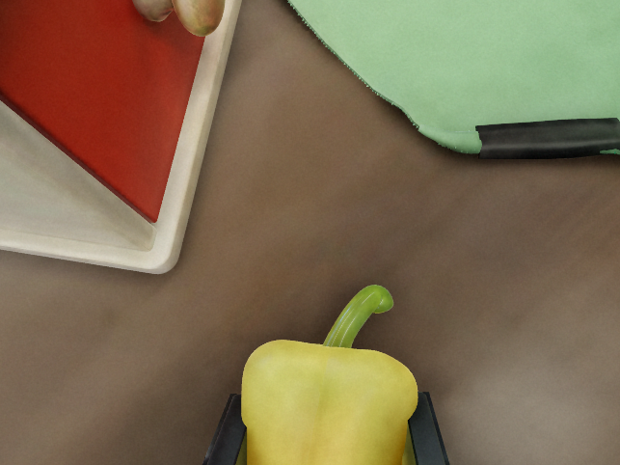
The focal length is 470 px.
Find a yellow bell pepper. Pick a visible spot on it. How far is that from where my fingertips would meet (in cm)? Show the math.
Where the fingertips would meet: at (330, 423), depth ≈ 12.9 cm
Yellow bell pepper: at (308, 410), depth ≈ 10.6 cm
Ahead = object depth - fingertip depth = 10.6 - 12.9 = -2.3 cm
Right of the fingertips ≈ -0.4 cm
Down from the fingertips ≈ -1.0 cm
Distance = √(ahead² + right² + down²) = √((-2.3)² + (-0.4)² + (-1.0)²) = 2.5 cm
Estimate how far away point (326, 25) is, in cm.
18.8
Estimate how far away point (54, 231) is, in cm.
15.2
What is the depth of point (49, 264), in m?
0.170
